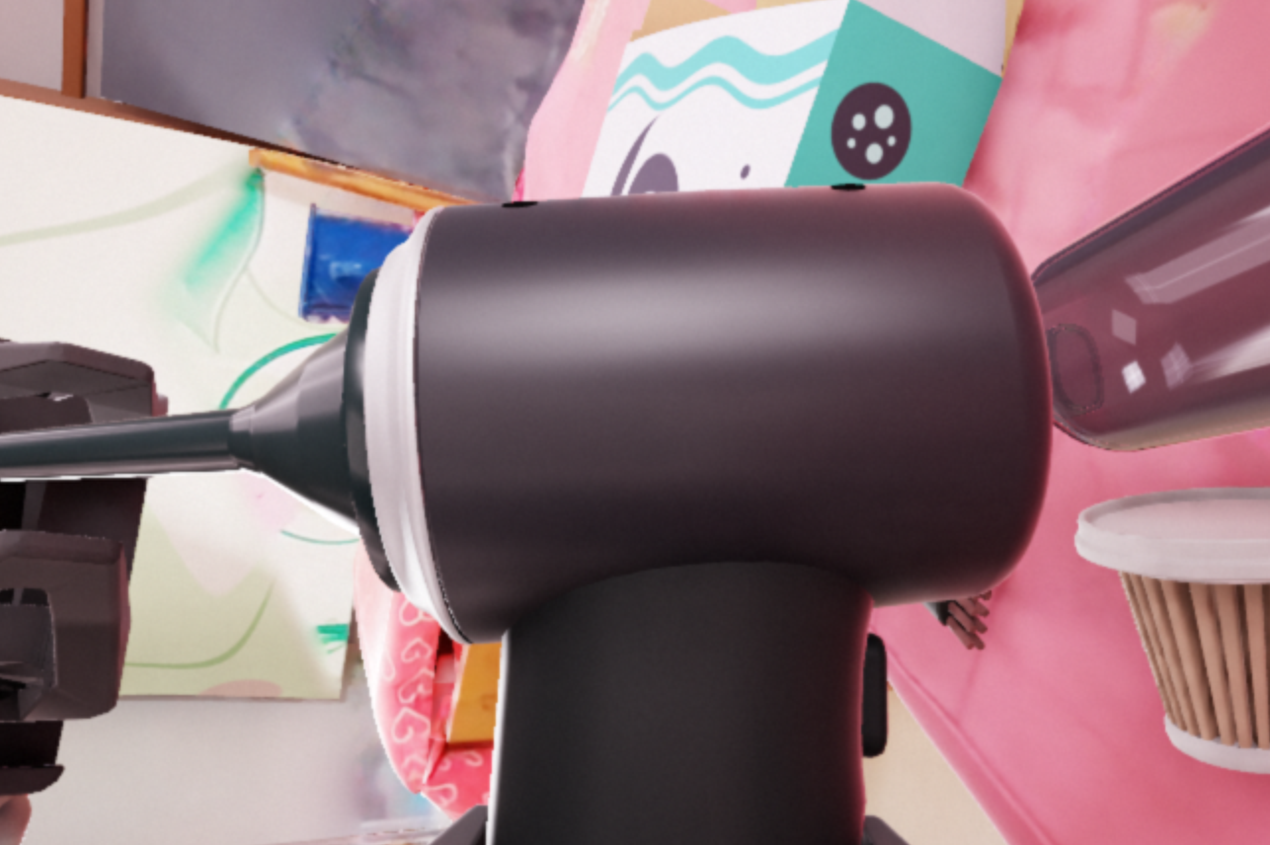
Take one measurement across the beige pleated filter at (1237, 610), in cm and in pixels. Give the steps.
Real size ≈ 5.7 cm
Edge pixels: (1237, 488), (1237, 769)
Apparent size = 769 - 488 = 281 px
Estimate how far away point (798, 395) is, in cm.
8.6
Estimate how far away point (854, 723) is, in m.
0.095
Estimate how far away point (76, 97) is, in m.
0.776
